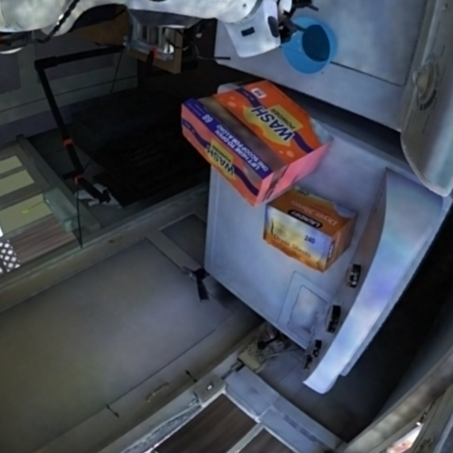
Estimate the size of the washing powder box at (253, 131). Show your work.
Actual size: about 25.1 cm
Edges: (216, 93), (299, 178)
Size in the image = sqrt((299 - 216)^2 + (178 - 93)^2) = 119 px
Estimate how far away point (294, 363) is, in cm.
122.1
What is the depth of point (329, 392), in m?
1.125
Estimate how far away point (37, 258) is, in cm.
147.6
